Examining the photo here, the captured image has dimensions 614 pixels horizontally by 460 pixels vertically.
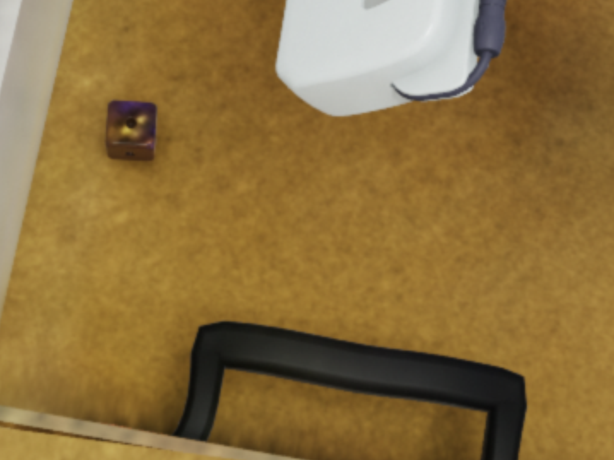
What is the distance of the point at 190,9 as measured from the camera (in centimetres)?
98.9

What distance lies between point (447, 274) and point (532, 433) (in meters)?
0.136

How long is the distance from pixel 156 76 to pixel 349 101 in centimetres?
50.7

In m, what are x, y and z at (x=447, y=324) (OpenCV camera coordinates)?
(0.107, 0.072, 0.947)

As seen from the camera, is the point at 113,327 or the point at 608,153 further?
the point at 608,153

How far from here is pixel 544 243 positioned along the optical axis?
972 millimetres

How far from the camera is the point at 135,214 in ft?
3.090

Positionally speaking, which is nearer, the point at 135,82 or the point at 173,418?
the point at 173,418

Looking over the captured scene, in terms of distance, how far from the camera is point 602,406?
94.4cm

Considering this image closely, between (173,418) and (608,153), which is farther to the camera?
(608,153)

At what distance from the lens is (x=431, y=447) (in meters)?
0.922

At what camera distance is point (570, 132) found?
39.29 inches

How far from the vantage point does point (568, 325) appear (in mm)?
957

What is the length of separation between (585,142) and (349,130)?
0.626 feet

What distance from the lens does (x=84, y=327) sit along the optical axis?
3.006 feet

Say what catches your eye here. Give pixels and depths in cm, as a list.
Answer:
- black drawer handle [301, 349]: 77.1 cm
- dark brown block [134, 142]: 91.7 cm

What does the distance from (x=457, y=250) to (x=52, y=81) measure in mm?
338

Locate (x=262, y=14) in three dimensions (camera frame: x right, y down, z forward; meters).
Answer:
(-0.036, -0.173, 0.994)
